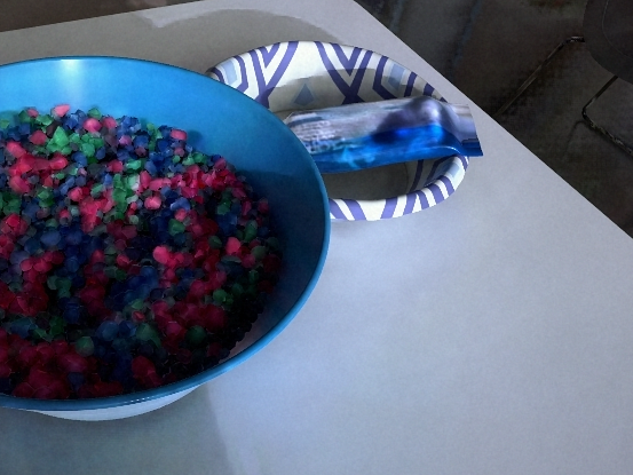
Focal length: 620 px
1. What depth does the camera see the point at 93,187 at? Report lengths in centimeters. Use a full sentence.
In this image, the depth of the point at 93,187 is roughly 26.9 cm.
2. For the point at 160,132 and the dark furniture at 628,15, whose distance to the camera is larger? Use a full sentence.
Seen from the camera, of the point at 160,132 and the dark furniture at 628,15 the further one is the dark furniture at 628,15.
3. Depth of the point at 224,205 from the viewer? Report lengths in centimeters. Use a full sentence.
The camera sees the point at 224,205 at a depth of 27.7 cm.
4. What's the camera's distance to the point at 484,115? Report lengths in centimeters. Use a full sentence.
The camera is separated from the point at 484,115 by 43.0 cm.
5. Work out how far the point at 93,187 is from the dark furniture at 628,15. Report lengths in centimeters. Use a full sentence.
The point at 93,187 and the dark furniture at 628,15 sit about 135.4 cm from each other.
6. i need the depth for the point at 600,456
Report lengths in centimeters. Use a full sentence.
The estimated depth of the point at 600,456 from the camera is 26.9 cm.
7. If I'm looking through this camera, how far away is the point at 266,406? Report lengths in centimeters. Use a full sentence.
The picture puts the point at 266,406 at a depth of 25.6 cm.
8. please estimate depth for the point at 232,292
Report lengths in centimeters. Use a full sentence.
The camera sees the point at 232,292 at a depth of 24.7 cm.
